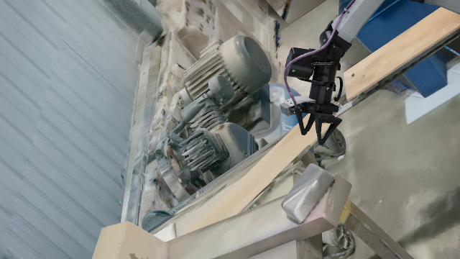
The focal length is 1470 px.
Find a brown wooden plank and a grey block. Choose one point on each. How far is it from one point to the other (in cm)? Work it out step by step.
Brown wooden plank: pixel (353, 80), depth ≈ 414.7 cm
Grey block: pixel (313, 183), depth ≈ 373.1 cm
Difference in the image plane ≈ 30.7 cm
Depth difference = 414.7 - 373.1 = 41.6 cm
Straight-line distance = √(difference in the image plane² + depth difference²) = √(30.7² + 41.6²) = 51.7 cm
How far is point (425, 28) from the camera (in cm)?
406.1
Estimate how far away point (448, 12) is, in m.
4.029
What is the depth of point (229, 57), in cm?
524.0
